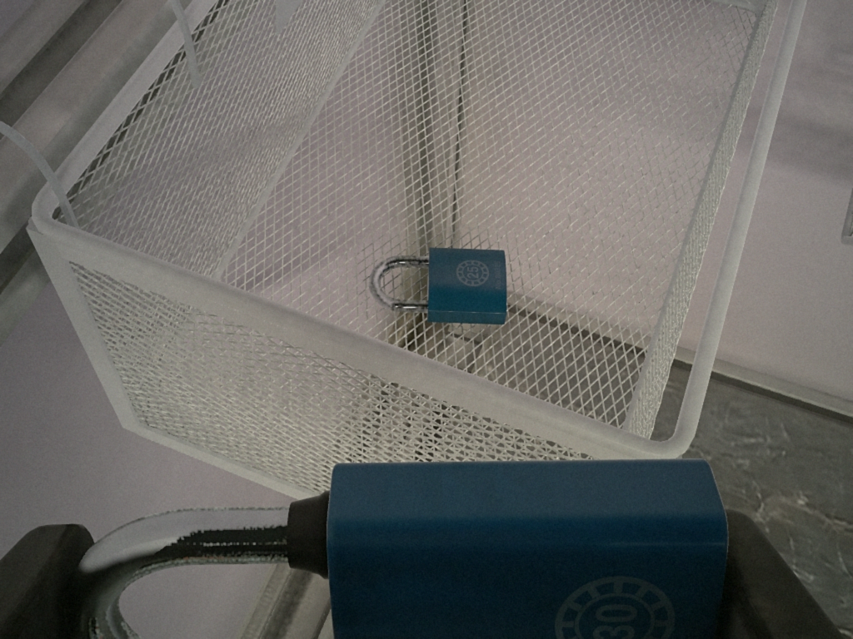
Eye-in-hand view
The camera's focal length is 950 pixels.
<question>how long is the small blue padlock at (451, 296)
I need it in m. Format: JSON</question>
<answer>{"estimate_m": 0.043}</answer>
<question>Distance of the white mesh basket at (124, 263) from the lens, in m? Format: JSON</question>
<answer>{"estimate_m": 0.190}</answer>
